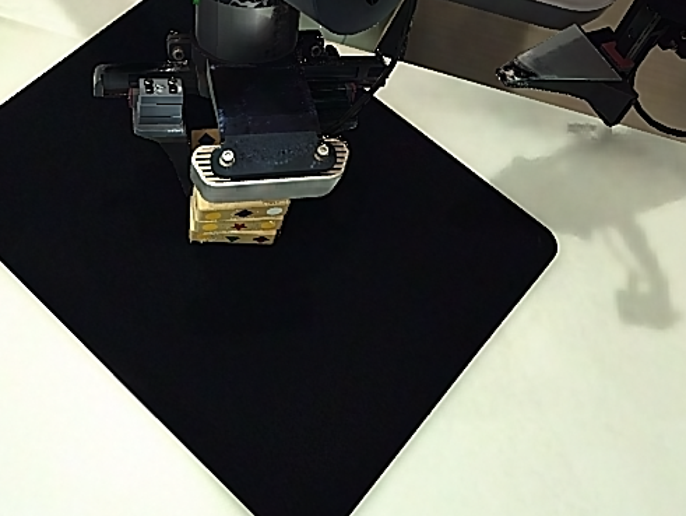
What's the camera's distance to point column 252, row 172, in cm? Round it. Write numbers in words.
Thirty-five centimetres.
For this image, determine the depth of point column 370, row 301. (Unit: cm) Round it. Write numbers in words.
Fifty centimetres.
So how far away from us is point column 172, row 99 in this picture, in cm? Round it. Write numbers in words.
Thirty-nine centimetres.
